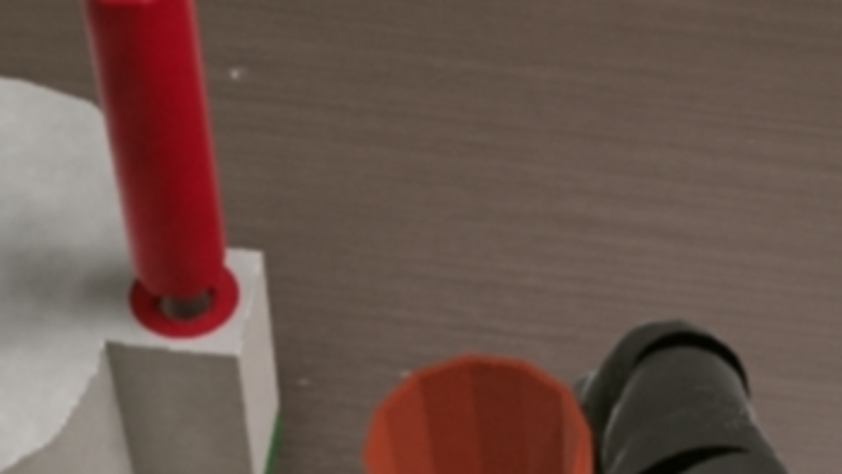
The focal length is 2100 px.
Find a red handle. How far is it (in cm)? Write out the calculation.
Pixel: (170, 172)
Edge pixels: (106, 137), (207, 118)
Apparent size = √((207 - 106)² + (137 - 118)²) = 103 px
Real size ≈ 1.9 cm
Depth = focal length × real size / apparent size = 2100 × 1.9 / 103 = 38.7 cm
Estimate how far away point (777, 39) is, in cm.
57.7
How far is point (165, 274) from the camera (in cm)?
42.0
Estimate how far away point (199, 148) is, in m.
0.395
